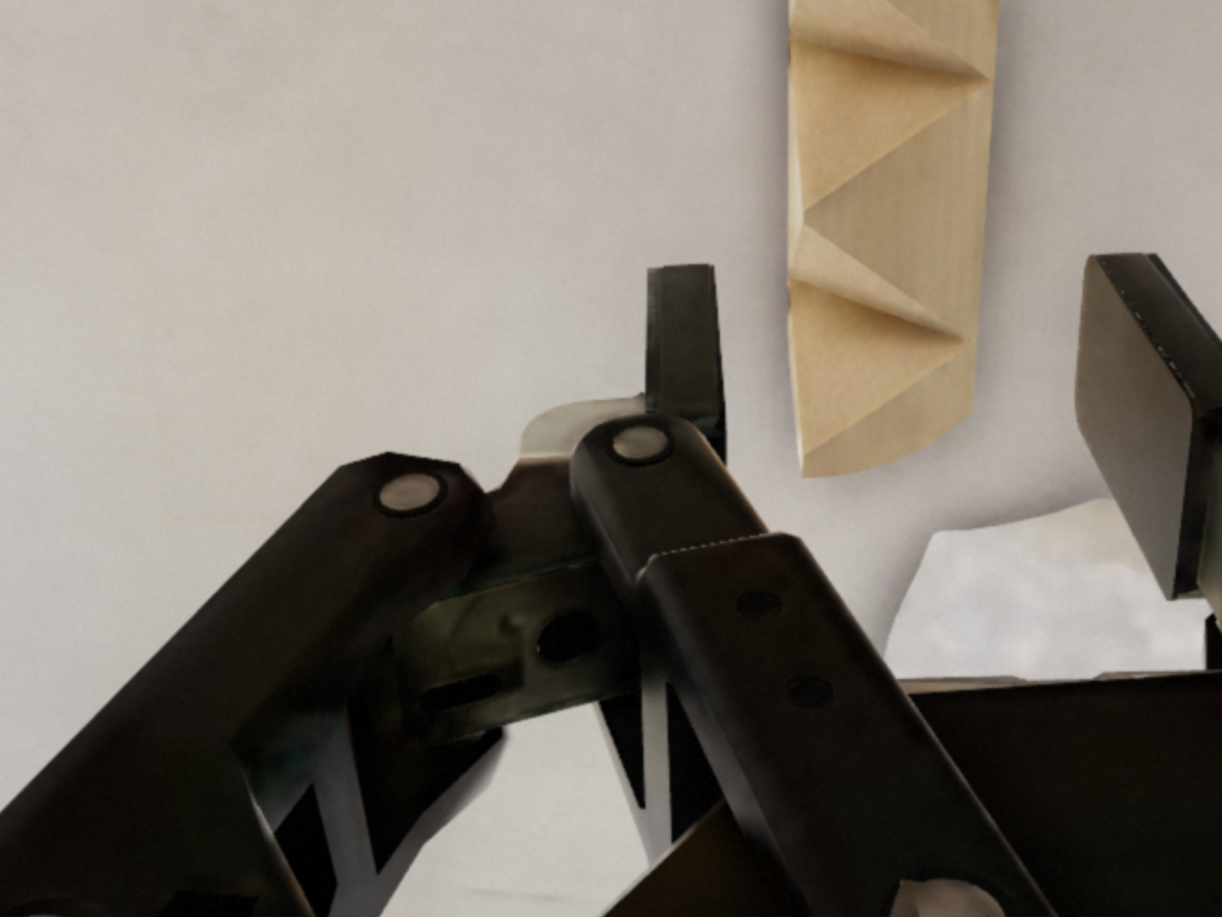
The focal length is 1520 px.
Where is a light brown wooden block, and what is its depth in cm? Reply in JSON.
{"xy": [912, 287], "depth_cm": 19.1}
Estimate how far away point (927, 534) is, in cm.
23.6
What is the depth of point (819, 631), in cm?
9.5
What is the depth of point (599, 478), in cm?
12.0
